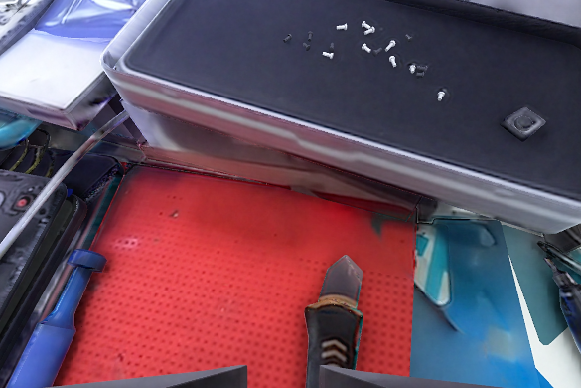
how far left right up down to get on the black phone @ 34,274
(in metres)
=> Adjust 0.119 m to the left and 0.031 m up.
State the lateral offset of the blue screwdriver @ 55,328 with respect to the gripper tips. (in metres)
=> 0.102 m to the left, approximately.
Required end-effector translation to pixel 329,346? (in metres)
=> Pixel 329,346 is 0.019 m to the right, 0.002 m up and 0.028 m forward.
